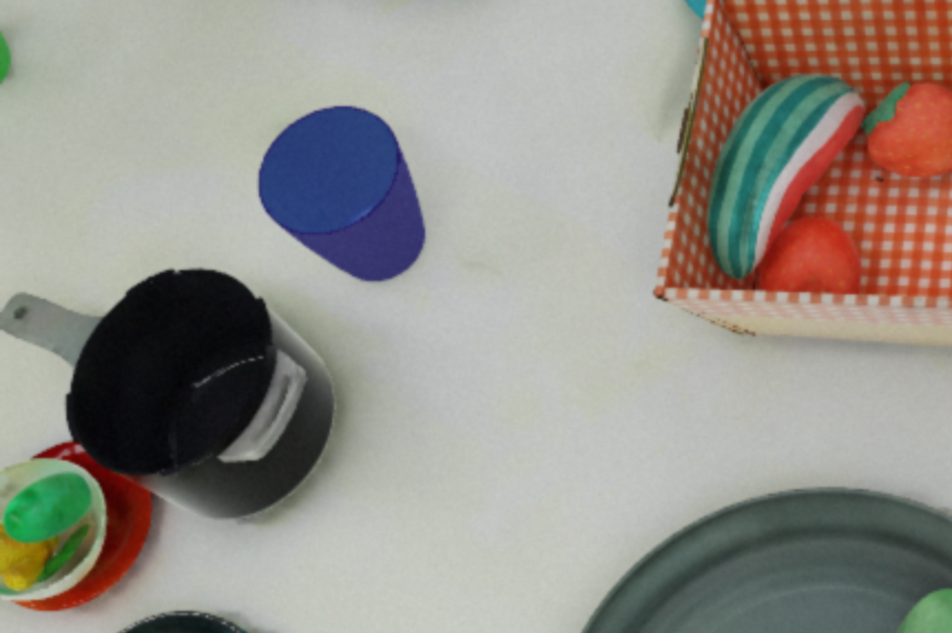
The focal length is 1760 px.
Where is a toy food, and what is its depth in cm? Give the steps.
Location: (29, 561)
Edge pixels: (11, 498), (70, 557)
Apparent size = √((70 - 11)² + (557 - 498)²) = 83 px
Physical size ≈ 4.3 cm
Distance = focal length · physical size / apparent size = 1760 · 4.3 / 83 = 91.2 cm
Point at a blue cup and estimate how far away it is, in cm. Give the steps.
Location: (348, 173)
Edge pixels: (279, 134), (424, 243)
Apparent size = √((424 - 279)² + (243 - 134)²) = 181 px
Physical size ≈ 9.6 cm
Distance = focal length · physical size / apparent size = 1760 · 9.6 / 181 = 93.3 cm
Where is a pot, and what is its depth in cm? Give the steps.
Location: (167, 368)
Edge pixels: (90, 455), (254, 292)
Apparent size = √((254 - 90)² + (455 - 292)²) = 231 px
Physical size ≈ 11.5 cm
Distance = focal length · physical size / apparent size = 1760 · 11.5 / 231 = 87.6 cm
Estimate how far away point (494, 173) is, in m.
0.992
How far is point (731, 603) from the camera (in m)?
0.854
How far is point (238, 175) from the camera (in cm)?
102.7
